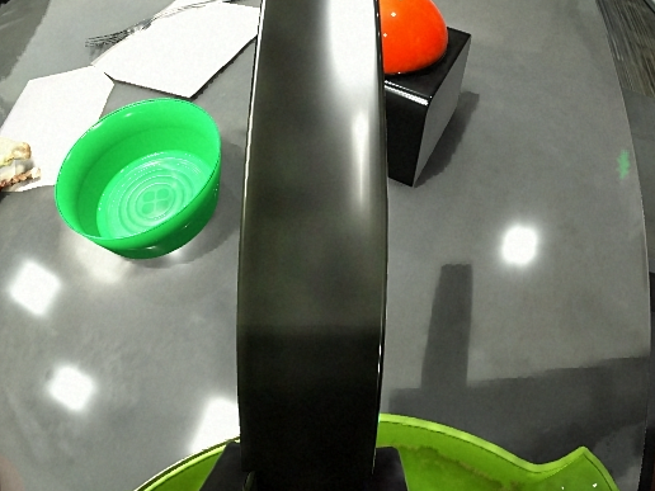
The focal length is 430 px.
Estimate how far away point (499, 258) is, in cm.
26.1
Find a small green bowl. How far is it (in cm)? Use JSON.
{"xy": [128, 171], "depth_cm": 30.4}
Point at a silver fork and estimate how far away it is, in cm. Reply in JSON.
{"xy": [132, 29], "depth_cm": 44.0}
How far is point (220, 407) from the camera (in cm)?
20.7
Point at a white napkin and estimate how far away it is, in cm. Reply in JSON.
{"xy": [224, 28], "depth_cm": 42.4}
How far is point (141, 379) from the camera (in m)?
0.214
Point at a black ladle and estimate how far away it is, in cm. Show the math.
Pixel: (317, 330)
Endpoints: (240, 223), (388, 227)
Size in pixels = √((388 − 240)² + (227 − 223)²) = 148 px
Real size ≈ 2.1 cm
Depth = focal length × real size ÷ size in pixels = 430 × 2.1 ÷ 148 = 6.1 cm
